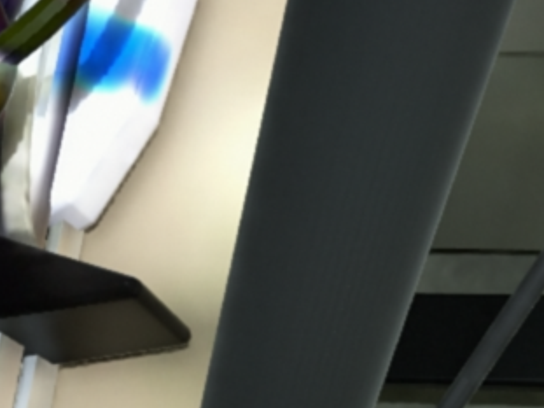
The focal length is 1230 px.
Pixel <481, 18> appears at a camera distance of 154 millimeters.
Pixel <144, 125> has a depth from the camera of 395 millimeters.
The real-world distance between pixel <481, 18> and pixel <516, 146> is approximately 833 millimeters.
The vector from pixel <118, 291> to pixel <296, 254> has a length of 156 millimeters.
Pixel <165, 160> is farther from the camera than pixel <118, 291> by 71 millimeters.
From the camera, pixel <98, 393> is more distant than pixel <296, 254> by 195 millimeters.
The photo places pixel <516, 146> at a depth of 970 millimeters.
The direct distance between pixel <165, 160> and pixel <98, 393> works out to 77 millimeters.
